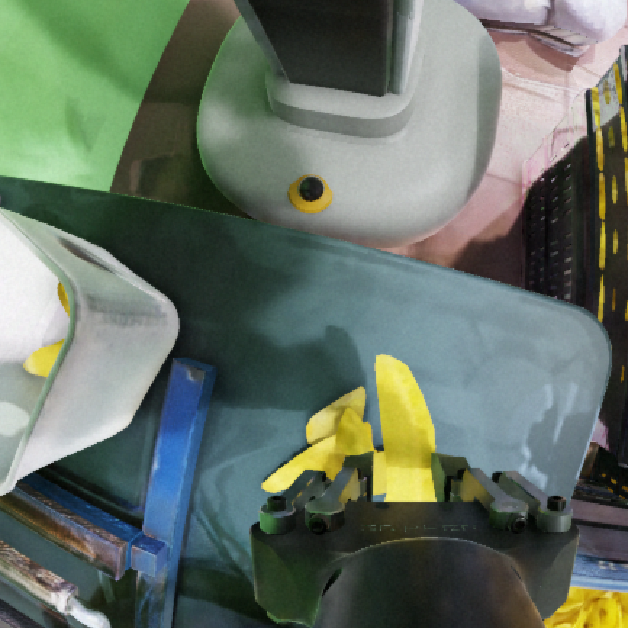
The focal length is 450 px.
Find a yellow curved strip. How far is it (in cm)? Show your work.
Location: (416, 430)
Edge pixels: (381, 430), (433, 426)
Apparent size = sqrt((433 - 381)**2 + (430 - 426)**2) = 52 px
Actual size ~ 2.6 cm
Distance = focal length * actual size / apparent size = 450 * 2.6 / 52 = 22.5 cm
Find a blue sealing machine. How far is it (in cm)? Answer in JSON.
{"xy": [29, 505], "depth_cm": 23.3}
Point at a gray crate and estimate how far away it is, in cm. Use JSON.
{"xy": [612, 563], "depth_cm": 38.5}
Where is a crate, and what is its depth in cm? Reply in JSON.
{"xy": [569, 221], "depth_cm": 70.1}
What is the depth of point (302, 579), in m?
0.10
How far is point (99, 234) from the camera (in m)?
0.29
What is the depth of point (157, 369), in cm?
28.4
